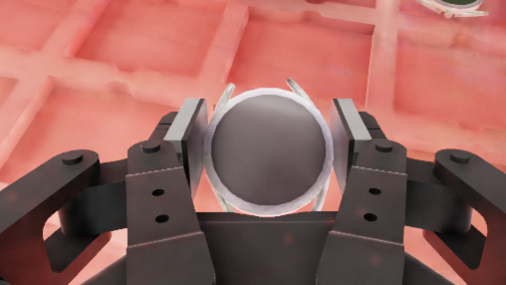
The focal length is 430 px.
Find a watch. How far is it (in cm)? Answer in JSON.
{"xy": [283, 136], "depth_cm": 15.1}
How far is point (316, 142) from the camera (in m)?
0.151
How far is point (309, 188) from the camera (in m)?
0.146
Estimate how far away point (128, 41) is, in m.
0.300
